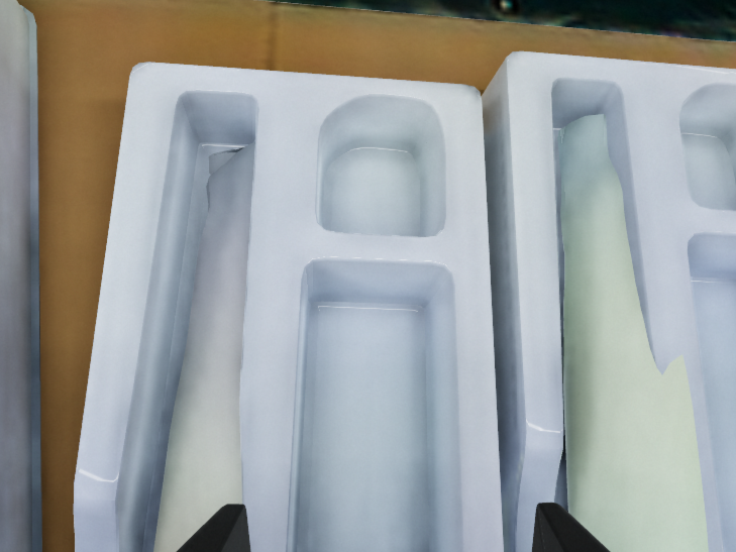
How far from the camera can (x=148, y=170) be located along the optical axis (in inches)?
7.77

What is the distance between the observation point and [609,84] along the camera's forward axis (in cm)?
22.3

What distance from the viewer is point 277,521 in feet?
0.567

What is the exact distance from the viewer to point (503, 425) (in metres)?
0.201

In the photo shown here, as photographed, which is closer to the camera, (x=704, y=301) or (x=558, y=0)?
(x=704, y=301)

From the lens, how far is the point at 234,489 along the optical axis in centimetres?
17.6

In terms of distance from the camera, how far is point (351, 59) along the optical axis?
0.256m

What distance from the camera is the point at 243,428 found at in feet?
0.587

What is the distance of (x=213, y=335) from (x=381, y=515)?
0.224 feet

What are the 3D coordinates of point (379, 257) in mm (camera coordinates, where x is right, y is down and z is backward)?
(3, -5, -196)

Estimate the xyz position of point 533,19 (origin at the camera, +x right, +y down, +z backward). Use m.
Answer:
(0.062, -0.096, -0.272)

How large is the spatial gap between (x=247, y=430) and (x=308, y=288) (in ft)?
0.155

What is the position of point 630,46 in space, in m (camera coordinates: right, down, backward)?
(0.098, -0.085, -0.270)

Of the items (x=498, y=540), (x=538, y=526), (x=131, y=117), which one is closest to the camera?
(x=538, y=526)

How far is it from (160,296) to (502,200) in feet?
0.328

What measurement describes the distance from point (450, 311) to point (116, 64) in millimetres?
142

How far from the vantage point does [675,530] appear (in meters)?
0.179

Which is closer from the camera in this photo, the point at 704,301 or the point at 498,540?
the point at 498,540

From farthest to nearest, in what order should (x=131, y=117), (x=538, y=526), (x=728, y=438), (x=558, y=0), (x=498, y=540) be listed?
(x=558, y=0) > (x=728, y=438) > (x=131, y=117) > (x=498, y=540) > (x=538, y=526)

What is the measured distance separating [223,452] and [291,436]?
17 millimetres

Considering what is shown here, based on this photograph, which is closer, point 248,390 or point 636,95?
point 248,390

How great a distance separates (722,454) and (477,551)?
94mm

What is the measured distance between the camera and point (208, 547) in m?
0.089
